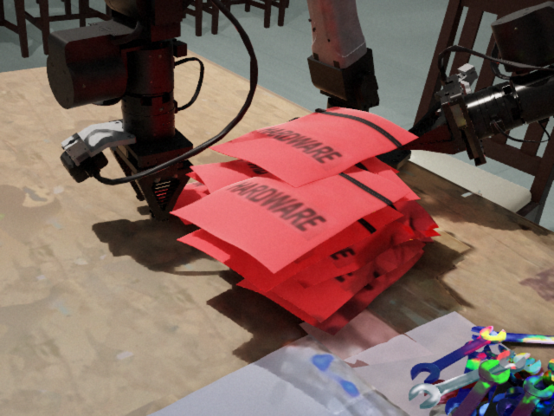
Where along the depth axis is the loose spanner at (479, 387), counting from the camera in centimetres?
56.7 cm, roughly.
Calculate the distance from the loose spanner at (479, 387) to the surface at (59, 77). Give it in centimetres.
They're about 48.4 cm apart.
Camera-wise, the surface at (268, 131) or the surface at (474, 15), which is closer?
The surface at (268, 131).
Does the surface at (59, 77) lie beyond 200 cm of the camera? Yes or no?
No.
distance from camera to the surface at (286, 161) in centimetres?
Depth: 63.0 cm.
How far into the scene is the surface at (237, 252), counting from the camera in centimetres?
I'd estimate 62.0 cm.
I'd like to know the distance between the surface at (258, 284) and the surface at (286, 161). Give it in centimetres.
Best guess: 12.2 cm.
